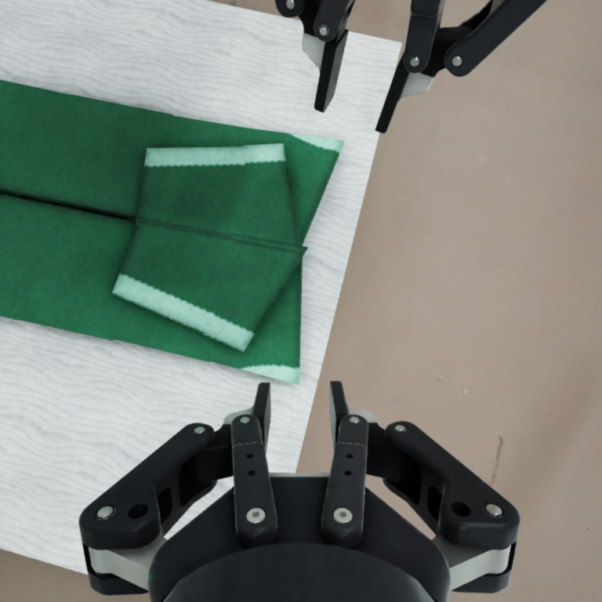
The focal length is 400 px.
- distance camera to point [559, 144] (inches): 15.3
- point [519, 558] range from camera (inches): 13.2
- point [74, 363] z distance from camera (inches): 10.8
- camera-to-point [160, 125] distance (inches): 11.4
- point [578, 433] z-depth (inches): 13.7
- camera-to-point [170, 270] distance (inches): 10.6
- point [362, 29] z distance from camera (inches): 16.1
